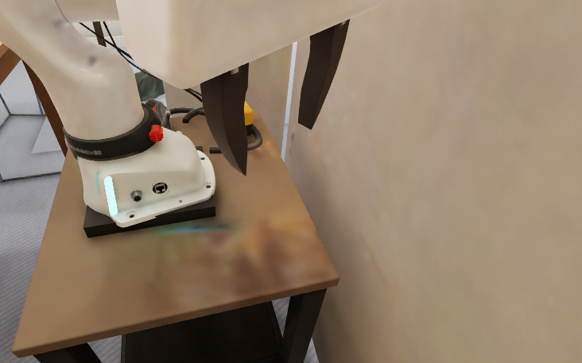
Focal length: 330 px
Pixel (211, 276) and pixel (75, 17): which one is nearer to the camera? pixel (75, 17)
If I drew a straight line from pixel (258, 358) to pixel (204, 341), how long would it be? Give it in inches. 5.1 inches
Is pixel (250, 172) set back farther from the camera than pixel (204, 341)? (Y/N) N
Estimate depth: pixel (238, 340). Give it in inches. 31.3 inches
